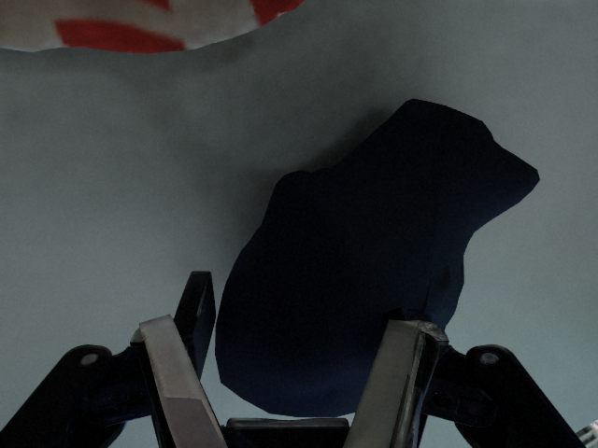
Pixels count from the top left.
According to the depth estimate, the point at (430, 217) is 17.0 centimeters from the camera.
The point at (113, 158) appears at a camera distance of 18.7 centimeters.
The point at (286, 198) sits 14.5 centimeters from the camera.
